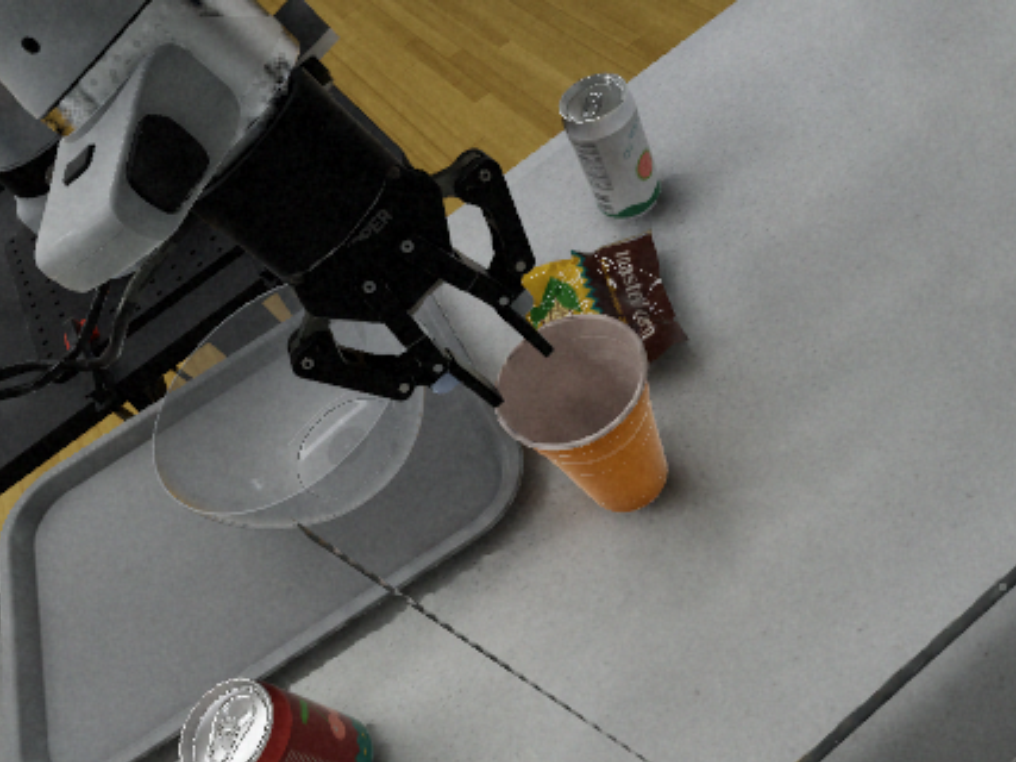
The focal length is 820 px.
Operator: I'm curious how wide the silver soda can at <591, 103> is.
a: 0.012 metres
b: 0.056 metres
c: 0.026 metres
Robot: b
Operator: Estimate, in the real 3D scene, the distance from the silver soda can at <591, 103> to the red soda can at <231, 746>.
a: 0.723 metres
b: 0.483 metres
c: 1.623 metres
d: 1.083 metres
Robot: b
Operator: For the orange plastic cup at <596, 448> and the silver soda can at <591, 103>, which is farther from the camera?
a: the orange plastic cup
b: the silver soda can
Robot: b
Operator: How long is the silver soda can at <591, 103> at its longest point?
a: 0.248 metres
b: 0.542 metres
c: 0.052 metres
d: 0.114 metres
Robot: d
